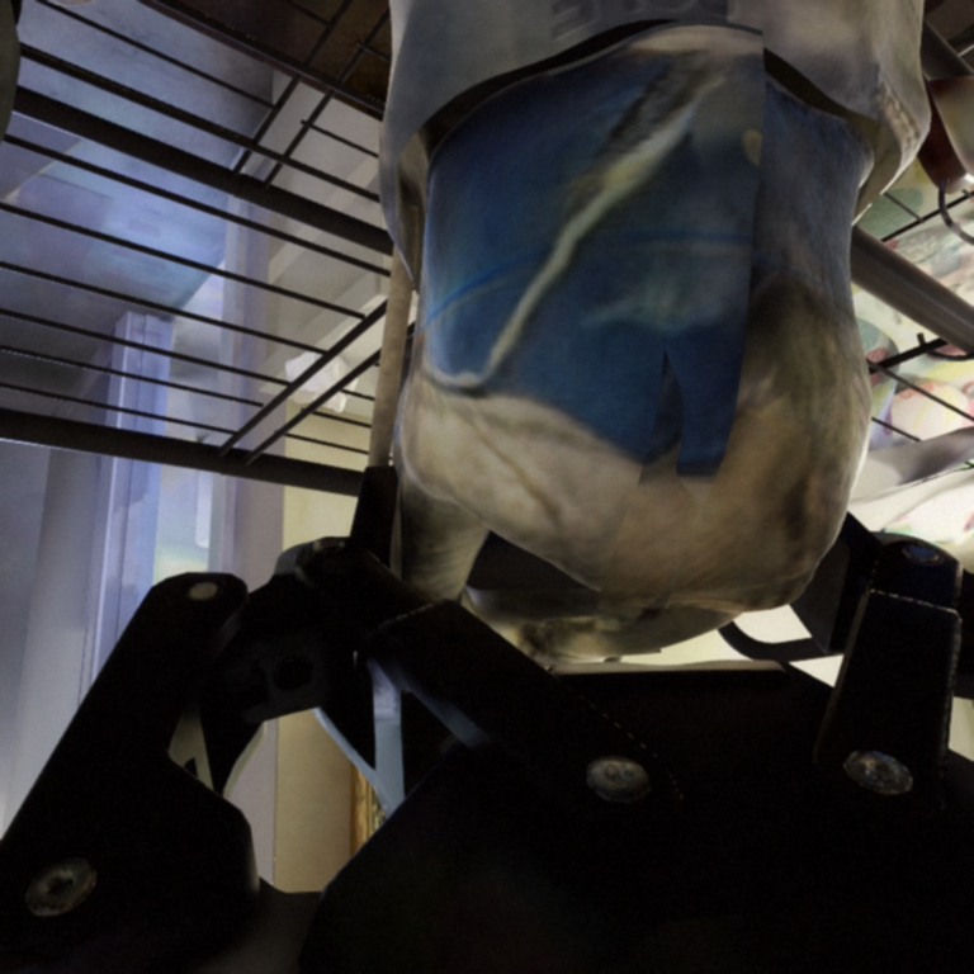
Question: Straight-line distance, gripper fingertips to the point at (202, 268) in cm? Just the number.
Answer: 15.3

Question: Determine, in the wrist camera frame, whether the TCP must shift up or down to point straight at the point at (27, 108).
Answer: up

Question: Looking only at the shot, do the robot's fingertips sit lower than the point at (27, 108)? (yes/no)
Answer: yes

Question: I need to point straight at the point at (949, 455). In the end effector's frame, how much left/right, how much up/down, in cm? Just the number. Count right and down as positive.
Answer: (22.6, 8.1)

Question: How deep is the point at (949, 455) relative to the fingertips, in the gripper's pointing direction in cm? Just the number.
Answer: 20.0

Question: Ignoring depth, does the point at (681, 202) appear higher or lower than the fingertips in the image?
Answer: higher

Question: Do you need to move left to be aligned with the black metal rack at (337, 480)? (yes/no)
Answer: yes

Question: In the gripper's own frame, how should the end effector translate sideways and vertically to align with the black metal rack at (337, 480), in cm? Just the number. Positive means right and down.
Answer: (-8.7, 11.0)

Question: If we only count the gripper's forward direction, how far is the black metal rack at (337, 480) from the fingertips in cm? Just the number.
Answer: 25.1

